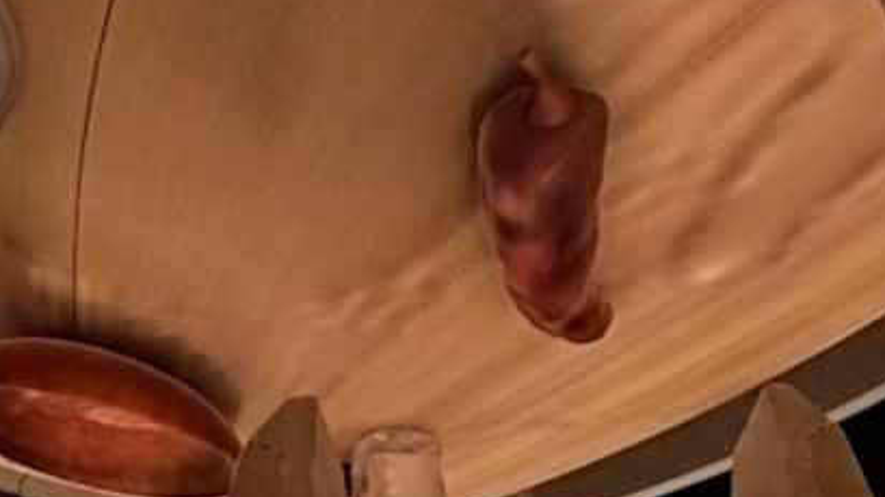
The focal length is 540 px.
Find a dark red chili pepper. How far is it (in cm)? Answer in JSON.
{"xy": [544, 197], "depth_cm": 13.9}
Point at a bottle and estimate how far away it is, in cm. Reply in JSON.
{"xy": [401, 480], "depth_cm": 34.3}
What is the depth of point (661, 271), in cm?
24.5
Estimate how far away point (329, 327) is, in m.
0.25
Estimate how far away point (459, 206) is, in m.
0.19
